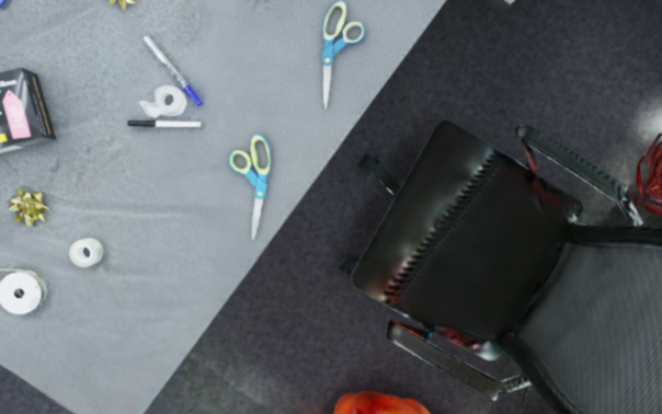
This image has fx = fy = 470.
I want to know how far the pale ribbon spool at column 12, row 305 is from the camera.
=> Around 35.9 inches
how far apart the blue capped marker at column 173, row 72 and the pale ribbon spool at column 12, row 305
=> Around 21.5 inches
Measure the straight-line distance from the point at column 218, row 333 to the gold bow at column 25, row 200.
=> Around 36.6 inches
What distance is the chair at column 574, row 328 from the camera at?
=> Around 42.7 inches
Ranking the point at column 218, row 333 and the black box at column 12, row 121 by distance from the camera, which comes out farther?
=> The point at column 218, row 333
